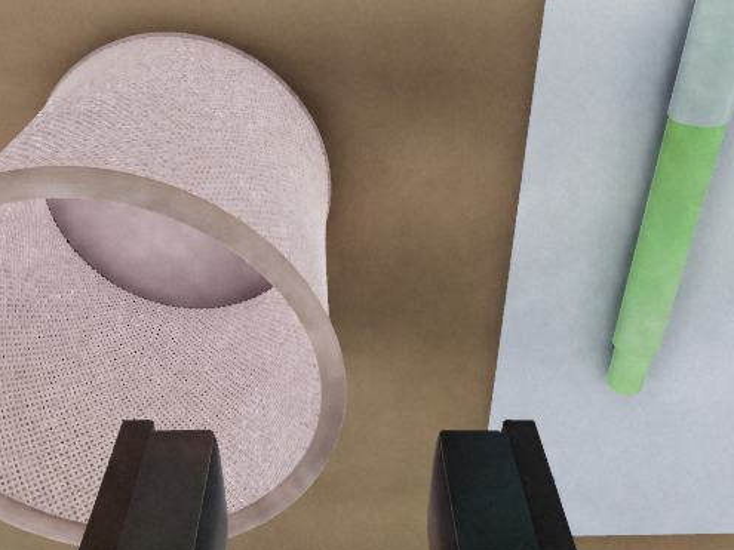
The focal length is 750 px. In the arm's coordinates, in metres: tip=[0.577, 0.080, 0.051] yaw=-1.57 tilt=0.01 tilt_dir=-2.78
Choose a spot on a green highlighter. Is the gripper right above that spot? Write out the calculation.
Green highlighter: pixel (670, 197)
Spot straight below the gripper: (327, 401)
Offset right in the picture ≈ 0.093 m
Offset up in the picture ≈ 0.004 m
Picture right, in the arm's axes = (cos(yaw), sin(yaw)) = (cos(-1.57), sin(-1.57)) = (0.001, -1.000)
Picture up, in the arm's axes = (-sin(yaw), cos(yaw)) = (1.000, 0.001)
Move = offset right × picture right + offset up × picture up = 0.093 × (0.001, -1.000) + 0.004 × (1.000, 0.001) = (0.004, -0.093) m
Target = tip + move = (0.577, 0.080) + (0.004, -0.093) = (0.581, -0.013) m
Distance to move = √(0.004² + (-0.093)²) = 0.093 m
Lined up (within 0.02 m)? 0.093 ≥ 0.02, so no
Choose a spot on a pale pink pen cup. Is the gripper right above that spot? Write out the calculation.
Pale pink pen cup: pixel (218, 151)
Spot straight below the gripper: (327, 401)
Offset right in the picture ≈ -0.021 m
Offset up in the picture ≈ 0.036 m
Picture right, in the arm's axes = (cos(yaw), sin(yaw)) = (cos(-1.57), sin(-1.57)) = (0.001, -1.000)
Picture up, in the arm's axes = (-sin(yaw), cos(yaw)) = (1.000, 0.001)
Move = offset right × picture right + offset up × picture up = -0.021 × (0.001, -1.000) + 0.036 × (1.000, 0.001) = (0.036, 0.021) m
Target = tip + move = (0.577, 0.080) + (0.036, 0.021) = (0.613, 0.101) m
Distance to move = √(0.036² + 0.021²) = 0.042 m
Lined up (within 0.02 m)? 0.042 ≥ 0.02, so no
